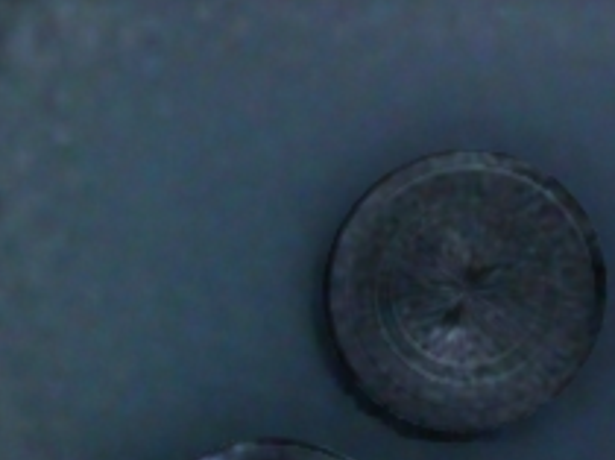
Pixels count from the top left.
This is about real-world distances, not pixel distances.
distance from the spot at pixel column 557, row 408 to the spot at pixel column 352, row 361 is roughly 20 millimetres
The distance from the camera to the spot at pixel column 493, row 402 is 121 millimetres.
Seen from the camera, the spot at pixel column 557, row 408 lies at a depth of 125 millimetres.
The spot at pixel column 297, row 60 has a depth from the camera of 124 millimetres.
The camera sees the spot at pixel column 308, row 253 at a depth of 123 millimetres.
